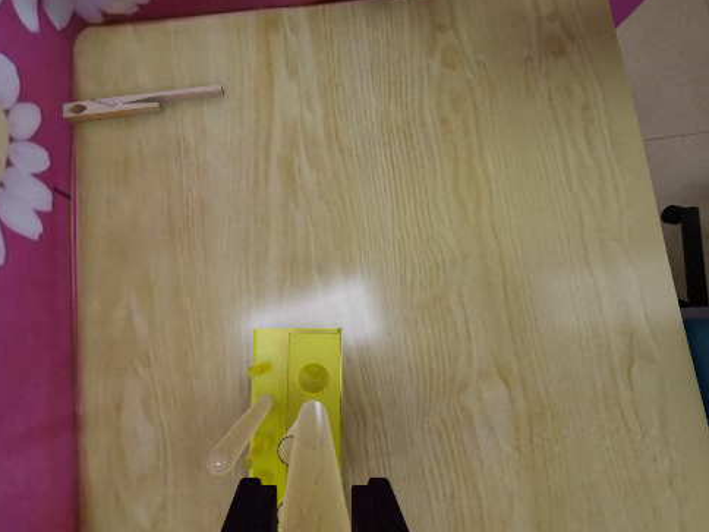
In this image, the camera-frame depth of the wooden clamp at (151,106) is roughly 14.3 inches.
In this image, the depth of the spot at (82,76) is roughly 14.8 inches.
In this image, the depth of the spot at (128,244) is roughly 13.8 inches.
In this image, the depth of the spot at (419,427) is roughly 14.0 inches.
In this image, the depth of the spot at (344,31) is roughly 16.4 inches.
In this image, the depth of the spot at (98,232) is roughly 13.8 inches.
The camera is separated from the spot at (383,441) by 13.7 inches.
